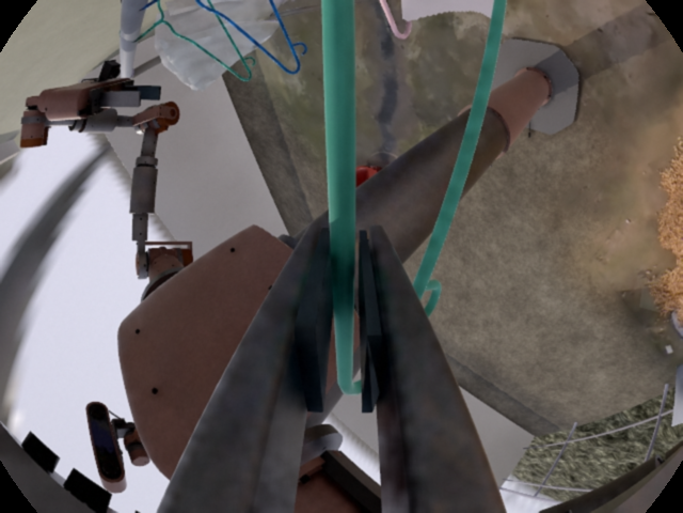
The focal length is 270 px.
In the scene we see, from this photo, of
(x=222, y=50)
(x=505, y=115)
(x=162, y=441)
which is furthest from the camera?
(x=222, y=50)

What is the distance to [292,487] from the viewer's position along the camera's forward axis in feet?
0.094

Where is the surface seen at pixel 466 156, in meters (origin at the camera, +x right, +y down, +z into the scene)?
(0.044, -0.035, 0.086)

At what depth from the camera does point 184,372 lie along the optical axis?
0.240 meters

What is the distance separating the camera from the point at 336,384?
0.318m

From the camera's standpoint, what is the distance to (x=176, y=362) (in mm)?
250

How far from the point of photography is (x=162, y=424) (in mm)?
202

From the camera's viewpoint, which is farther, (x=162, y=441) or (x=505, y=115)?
(x=505, y=115)

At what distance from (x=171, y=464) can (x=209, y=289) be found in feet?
0.712

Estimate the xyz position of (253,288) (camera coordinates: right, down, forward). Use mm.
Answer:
(-102, 36, 304)

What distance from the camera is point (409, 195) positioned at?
0.425 meters

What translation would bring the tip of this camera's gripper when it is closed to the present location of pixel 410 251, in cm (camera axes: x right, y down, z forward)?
(11.2, -1.0, 36.3)

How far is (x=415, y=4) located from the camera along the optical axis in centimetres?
18.5

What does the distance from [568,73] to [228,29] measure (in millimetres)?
1435

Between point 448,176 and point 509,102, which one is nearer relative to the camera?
point 448,176

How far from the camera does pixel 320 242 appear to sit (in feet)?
0.212

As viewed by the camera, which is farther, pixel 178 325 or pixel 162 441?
pixel 178 325

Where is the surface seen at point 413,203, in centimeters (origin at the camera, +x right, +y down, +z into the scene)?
(11.6, -8.5, 42.4)

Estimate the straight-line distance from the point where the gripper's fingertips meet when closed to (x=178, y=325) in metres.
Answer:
0.301

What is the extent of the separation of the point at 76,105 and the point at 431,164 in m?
0.582

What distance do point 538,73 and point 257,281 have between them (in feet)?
4.868

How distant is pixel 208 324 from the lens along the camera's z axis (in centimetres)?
28.0

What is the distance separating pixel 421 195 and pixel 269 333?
1.435ft

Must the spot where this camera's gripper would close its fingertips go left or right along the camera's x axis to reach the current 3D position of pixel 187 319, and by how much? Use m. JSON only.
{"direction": "left", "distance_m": 0.190}

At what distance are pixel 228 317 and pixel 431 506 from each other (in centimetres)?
30.1

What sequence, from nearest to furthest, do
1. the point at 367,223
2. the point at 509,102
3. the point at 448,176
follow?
1. the point at 367,223
2. the point at 448,176
3. the point at 509,102

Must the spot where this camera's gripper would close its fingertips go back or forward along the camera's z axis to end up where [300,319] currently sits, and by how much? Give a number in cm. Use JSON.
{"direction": "back", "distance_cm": 4.1}
